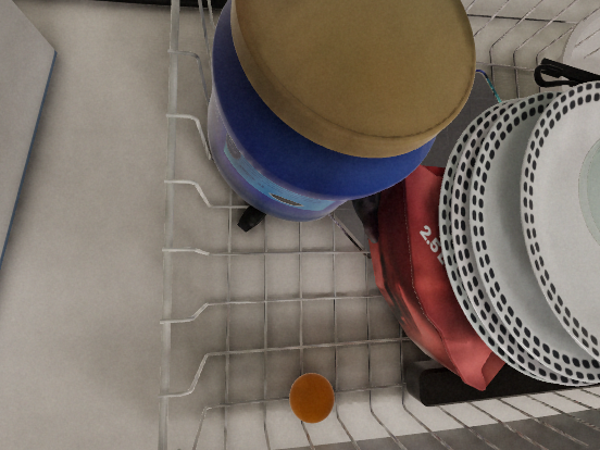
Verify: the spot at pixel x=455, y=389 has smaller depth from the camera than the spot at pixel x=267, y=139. no
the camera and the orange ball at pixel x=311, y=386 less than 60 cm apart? yes
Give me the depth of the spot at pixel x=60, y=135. ~30.1 cm
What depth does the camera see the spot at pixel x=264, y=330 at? ~31.0 cm
